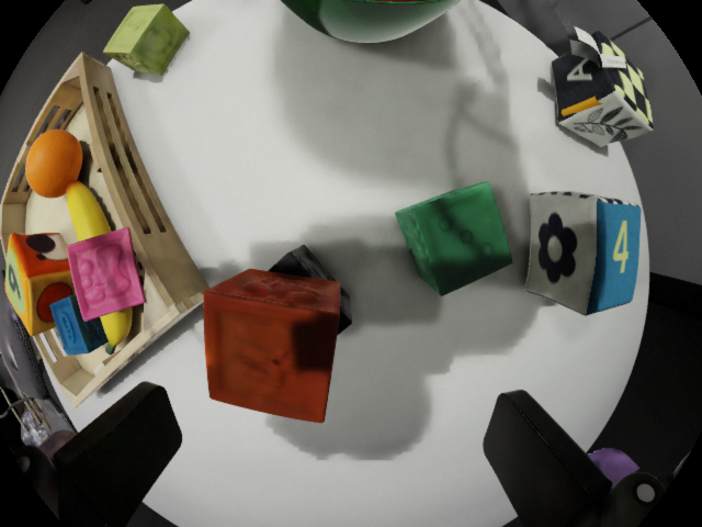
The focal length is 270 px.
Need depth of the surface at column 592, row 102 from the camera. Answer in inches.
Approx. 4.9in.
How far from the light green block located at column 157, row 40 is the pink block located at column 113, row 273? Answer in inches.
Approx. 7.9in.
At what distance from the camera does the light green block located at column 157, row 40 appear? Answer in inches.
Approx. 5.1in.
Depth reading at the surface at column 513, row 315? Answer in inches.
Approx. 8.3in.
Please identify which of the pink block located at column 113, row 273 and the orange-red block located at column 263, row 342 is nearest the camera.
The orange-red block.
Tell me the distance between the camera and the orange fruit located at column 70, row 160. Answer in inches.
Approx. 5.5in.
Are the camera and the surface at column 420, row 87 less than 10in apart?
Yes.
